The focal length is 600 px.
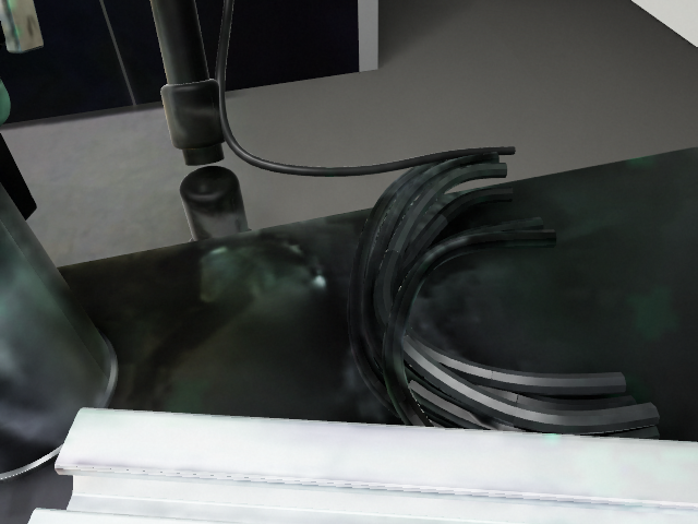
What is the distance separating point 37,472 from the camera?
18.2 centimetres

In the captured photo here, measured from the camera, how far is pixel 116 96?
174.3 cm

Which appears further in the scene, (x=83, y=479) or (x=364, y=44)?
(x=364, y=44)

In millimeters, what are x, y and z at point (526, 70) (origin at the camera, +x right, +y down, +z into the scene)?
(545, -589, 1843)

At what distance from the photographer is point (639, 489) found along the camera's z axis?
12.1 centimetres

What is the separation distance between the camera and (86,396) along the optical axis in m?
0.188

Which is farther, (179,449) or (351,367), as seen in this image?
(351,367)

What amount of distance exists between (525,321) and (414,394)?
2.31 inches

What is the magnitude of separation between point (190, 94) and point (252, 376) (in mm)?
114

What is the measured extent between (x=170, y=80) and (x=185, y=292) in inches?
3.35

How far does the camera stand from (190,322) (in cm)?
22.2

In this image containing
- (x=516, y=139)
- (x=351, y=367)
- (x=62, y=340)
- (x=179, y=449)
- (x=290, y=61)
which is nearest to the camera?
(x=179, y=449)

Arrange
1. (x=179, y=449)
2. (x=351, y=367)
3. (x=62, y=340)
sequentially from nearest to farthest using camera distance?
(x=179, y=449), (x=62, y=340), (x=351, y=367)

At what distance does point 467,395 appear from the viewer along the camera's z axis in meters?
0.174

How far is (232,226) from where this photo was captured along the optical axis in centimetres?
26.5

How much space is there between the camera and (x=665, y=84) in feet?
5.763

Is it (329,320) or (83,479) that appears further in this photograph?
(329,320)

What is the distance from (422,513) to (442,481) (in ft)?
0.040

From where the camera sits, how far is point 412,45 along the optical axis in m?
1.987

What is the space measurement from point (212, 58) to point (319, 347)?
1685mm

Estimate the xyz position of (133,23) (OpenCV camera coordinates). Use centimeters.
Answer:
(-58.1, -64.3, 161.6)

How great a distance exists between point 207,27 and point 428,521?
174.4 cm

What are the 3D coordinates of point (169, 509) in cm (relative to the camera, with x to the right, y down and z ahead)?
(-4.0, 5.5, 13.3)
